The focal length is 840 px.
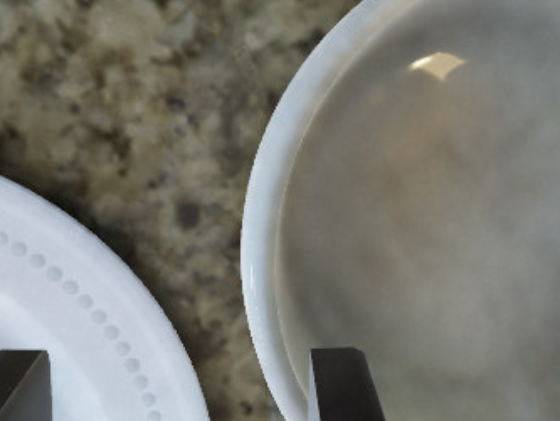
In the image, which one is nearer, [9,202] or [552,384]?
[9,202]

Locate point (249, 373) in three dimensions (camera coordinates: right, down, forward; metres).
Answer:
(-0.008, 0.045, 0.231)

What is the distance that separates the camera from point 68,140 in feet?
0.68

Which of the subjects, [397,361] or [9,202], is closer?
[9,202]

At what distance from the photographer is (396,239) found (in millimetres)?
225

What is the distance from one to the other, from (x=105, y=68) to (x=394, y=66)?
0.07 meters

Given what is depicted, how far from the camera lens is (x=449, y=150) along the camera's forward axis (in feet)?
0.73

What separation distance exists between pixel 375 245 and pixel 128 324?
0.220 feet

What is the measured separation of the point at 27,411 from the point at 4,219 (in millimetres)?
107

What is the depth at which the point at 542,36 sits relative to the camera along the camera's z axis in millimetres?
209

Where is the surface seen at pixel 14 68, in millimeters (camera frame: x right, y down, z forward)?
(-64, -34, 201)

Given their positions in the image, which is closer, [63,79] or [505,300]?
[63,79]

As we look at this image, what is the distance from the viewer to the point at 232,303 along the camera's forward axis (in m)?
0.23

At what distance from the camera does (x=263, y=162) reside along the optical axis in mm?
158

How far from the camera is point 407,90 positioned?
212mm

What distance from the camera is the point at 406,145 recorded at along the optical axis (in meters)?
0.22

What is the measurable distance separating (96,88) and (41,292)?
0.05 metres

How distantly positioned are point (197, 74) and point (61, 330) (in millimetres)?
72

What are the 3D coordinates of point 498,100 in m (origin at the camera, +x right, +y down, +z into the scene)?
(0.057, -0.029, 0.220)

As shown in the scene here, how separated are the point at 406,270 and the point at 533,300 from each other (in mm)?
37

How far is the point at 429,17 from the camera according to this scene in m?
0.19
